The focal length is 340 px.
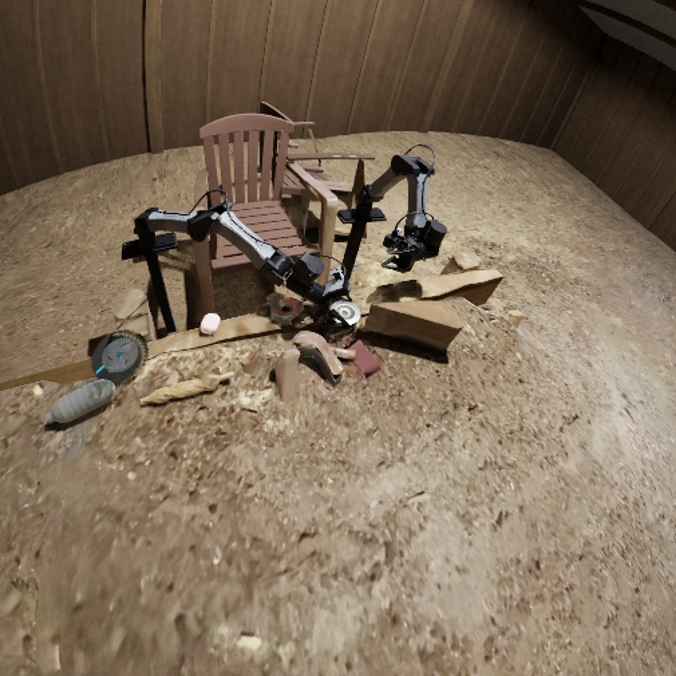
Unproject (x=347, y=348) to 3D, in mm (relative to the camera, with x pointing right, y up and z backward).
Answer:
(27, -31, -985)

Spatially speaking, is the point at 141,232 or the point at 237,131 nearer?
the point at 141,232

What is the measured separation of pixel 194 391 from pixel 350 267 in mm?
1019

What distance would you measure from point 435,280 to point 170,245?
960 mm

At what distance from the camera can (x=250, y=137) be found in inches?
48.97

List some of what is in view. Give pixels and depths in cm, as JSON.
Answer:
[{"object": "plastic bottle", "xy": [82, 398], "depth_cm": 65.0}, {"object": "brown wooden block", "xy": [423, 329], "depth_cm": 98.7}, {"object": "slatted armchair", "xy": [267, 221], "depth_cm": 137.1}, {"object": "pale wooden spindle", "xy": [159, 398], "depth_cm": 74.1}]

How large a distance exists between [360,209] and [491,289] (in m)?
0.66

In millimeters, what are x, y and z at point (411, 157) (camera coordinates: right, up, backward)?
(245, 602, -1005)

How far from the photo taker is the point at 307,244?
4.349 ft

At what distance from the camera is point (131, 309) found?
0.90m

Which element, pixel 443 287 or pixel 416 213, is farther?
pixel 443 287

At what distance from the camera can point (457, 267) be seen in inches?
51.58

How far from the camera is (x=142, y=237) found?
98.4 cm

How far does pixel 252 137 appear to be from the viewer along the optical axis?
49.07 inches

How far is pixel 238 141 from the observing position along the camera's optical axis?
1234 mm

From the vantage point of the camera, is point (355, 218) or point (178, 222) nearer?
point (178, 222)

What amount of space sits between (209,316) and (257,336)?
147mm

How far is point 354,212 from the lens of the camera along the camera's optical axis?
135.4cm
